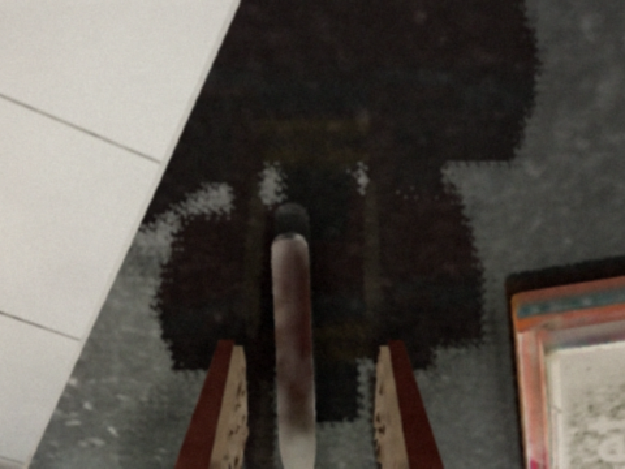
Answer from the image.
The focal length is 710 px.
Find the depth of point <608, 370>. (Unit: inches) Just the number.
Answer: 6.3
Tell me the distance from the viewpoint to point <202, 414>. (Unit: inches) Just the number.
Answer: 5.4
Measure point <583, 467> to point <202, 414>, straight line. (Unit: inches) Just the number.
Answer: 4.1
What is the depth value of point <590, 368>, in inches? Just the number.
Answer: 6.3
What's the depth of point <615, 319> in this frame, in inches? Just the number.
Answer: 6.2
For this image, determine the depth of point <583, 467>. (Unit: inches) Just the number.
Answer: 7.1
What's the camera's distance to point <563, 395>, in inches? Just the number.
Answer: 6.5
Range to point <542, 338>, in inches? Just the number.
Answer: 6.3
